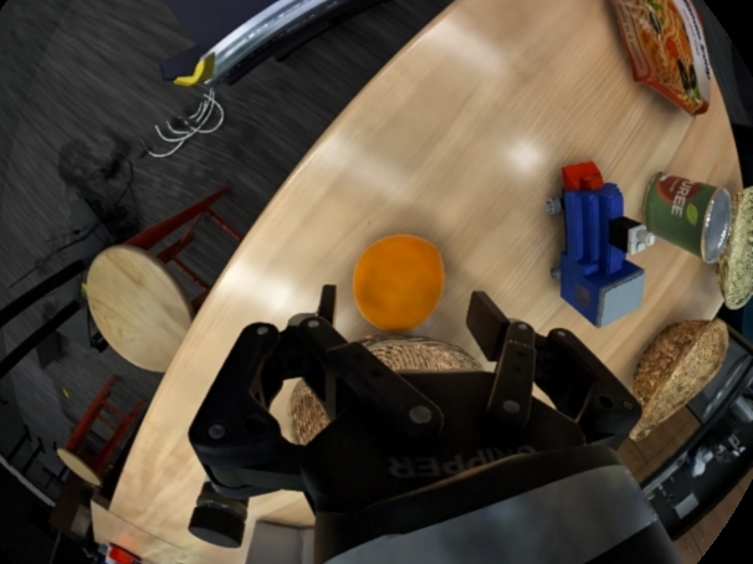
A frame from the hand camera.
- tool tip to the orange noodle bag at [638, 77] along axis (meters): 0.04
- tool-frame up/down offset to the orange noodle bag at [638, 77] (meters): up 0.18
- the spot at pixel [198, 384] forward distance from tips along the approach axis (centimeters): 5
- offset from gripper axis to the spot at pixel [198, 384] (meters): left 0.18, then down 0.12
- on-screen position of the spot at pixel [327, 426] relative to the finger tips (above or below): below
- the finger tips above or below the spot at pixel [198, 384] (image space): above
